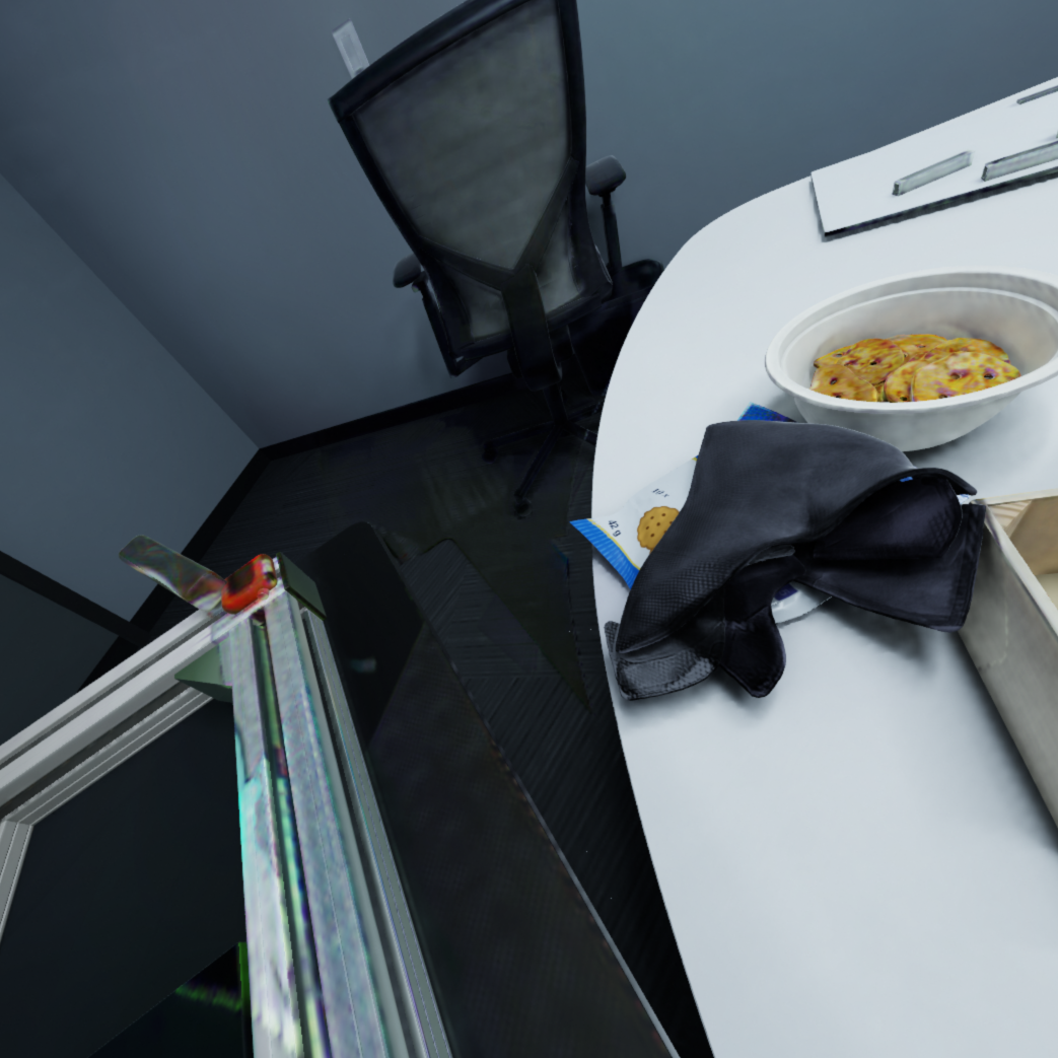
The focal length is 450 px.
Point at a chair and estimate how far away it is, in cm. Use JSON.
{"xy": [464, 197], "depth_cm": 113.6}
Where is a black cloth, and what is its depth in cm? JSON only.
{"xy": [760, 488], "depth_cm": 28.1}
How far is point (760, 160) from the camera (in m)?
1.403
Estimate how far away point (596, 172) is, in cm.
129.8
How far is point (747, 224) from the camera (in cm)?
59.3
